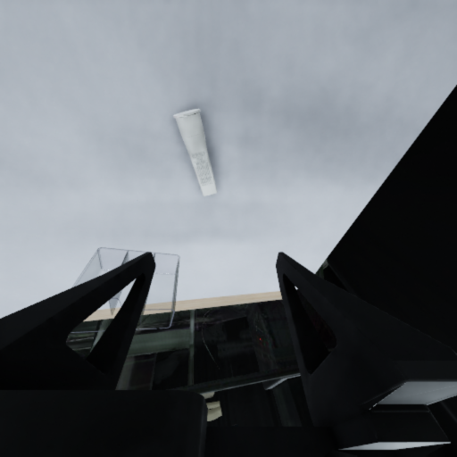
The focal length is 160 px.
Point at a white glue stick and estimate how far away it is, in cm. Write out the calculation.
Location: (206, 171)
Edge pixels: (195, 144), (208, 195)
Size in the image = sqrt((208 - 195)^2 + (195 - 144)^2) = 53 px
True size ≈ 6.0 cm
Distance = focal length * true size / size in the image = 160 * 6.0 / 53 = 18.1 cm
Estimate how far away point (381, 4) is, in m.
0.135
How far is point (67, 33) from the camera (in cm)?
12.1
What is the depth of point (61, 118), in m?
0.150
